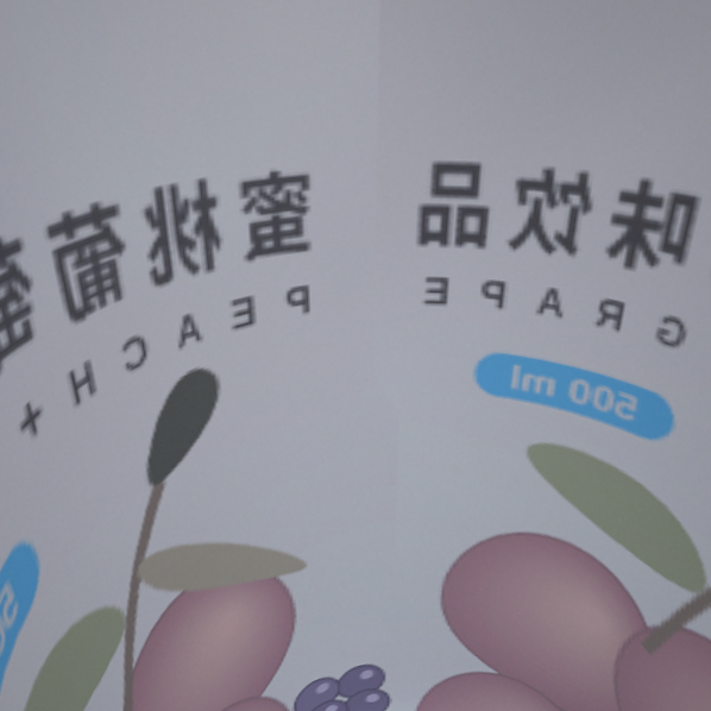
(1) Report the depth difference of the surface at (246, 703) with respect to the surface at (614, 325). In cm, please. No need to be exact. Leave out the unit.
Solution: 2
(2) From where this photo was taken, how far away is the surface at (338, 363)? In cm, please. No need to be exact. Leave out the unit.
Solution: 8
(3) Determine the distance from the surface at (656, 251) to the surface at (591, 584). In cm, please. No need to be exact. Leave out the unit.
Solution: 4
